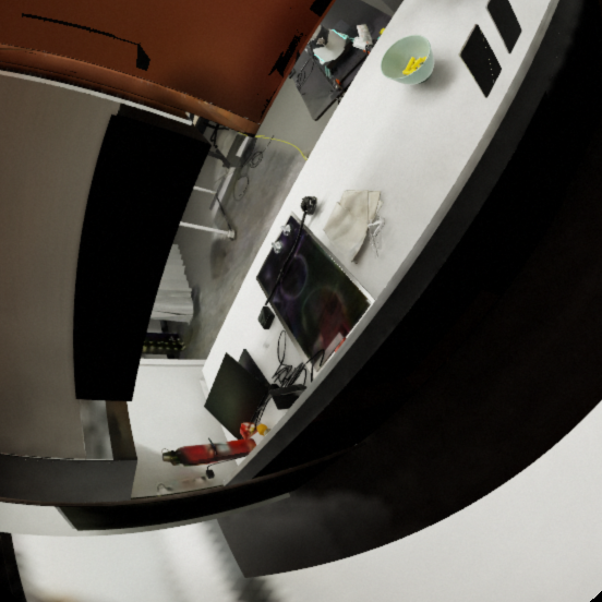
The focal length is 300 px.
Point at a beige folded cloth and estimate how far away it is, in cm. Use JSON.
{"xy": [351, 225], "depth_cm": 82.4}
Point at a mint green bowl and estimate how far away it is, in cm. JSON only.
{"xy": [398, 51], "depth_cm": 69.9}
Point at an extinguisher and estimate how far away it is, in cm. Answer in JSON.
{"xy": [195, 452], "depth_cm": 87.2}
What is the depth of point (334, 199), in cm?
91.1
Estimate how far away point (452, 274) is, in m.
0.703
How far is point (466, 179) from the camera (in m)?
0.494
